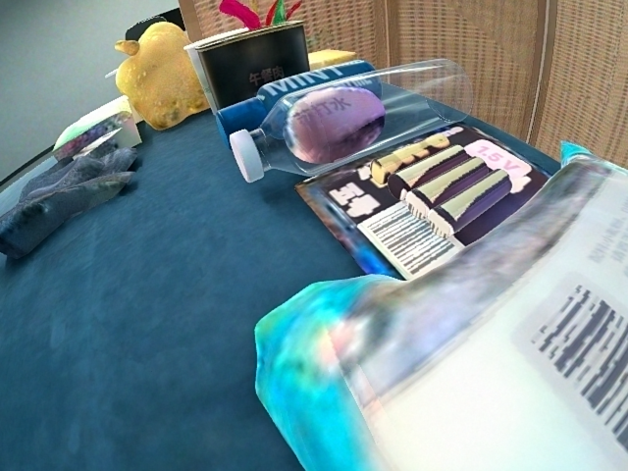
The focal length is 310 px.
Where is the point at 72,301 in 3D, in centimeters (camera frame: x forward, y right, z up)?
(14.1, -14.4, -4.0)

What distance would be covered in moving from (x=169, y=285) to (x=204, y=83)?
0.239 m

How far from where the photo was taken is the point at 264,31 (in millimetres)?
215

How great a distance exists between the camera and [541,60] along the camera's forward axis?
1.996ft

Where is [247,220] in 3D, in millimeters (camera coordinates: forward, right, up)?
(167, -36, 8)

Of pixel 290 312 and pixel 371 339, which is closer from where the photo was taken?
pixel 371 339

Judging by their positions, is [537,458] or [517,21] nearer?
[537,458]

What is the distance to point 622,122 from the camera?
1.406 ft

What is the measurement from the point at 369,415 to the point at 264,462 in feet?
0.175

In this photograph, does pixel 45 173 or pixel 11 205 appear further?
pixel 11 205

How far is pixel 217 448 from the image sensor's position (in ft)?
0.268

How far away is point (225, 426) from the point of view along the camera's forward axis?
88 millimetres

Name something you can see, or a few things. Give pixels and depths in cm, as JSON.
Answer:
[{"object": "clear bottle", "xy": [314, 116], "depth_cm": 15.0}, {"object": "grey cloth", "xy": [49, 201], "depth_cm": 19.8}]

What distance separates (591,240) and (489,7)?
837 mm

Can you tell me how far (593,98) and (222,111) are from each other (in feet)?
2.843

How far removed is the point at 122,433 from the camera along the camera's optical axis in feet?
0.281

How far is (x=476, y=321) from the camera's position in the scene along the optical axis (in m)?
0.050

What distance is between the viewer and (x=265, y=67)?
236 millimetres
